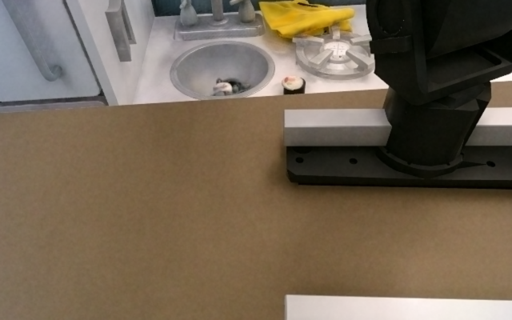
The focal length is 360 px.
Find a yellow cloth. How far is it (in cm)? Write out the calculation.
Location: (275, 14)
Endpoints: (266, 20), (353, 16)
Size in the image = √((353 − 266)² + (20 − 16)²) = 87 px
Actual size ≈ 14.2 cm
Distance = focal length × actual size ÷ size in the image = 360 × 14.2 ÷ 87 = 58.8 cm
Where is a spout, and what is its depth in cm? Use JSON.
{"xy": [218, 3], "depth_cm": 60.1}
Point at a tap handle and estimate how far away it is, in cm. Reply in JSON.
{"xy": [246, 15], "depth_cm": 61.5}
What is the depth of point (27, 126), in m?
0.334
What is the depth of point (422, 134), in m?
0.239
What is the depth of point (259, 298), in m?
0.221
